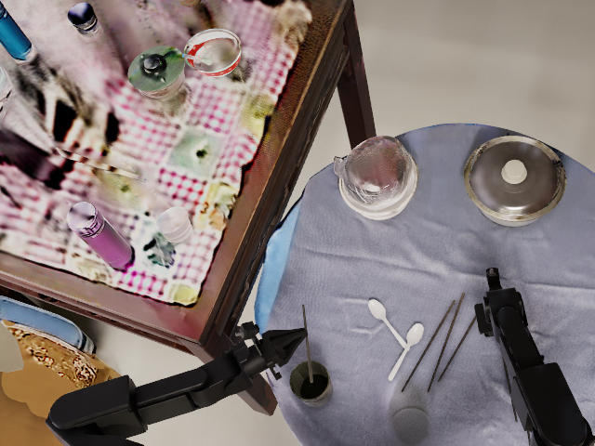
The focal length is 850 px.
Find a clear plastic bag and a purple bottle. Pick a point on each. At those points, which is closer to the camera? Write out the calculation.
Clear plastic bag: at (368, 162), depth ≈ 199.4 cm
Purple bottle: at (84, 212), depth ≈ 175.7 cm
Depths: 175.7 < 199.4
Answer: purple bottle
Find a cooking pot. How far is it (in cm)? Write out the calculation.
Pixel: (484, 210)
Edges: (475, 205), (554, 152)
Apparent size = √((554 - 475)² + (205 - 152)²) = 95 px
Physical size ≈ 22.8 cm
Depth = focal length · physical size / apparent size = 850 · 22.8 / 95 = 204.0 cm
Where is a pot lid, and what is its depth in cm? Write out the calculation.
Pixel: (516, 177)
Edges: (470, 178), (557, 178)
Apparent size = 557 - 470 = 87 px
Physical size ≈ 19.7 cm
Depth = focal length · physical size / apparent size = 850 · 19.7 / 87 = 192.5 cm
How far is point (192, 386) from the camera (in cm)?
167.0
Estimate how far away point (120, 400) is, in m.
1.656
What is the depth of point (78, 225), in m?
1.747
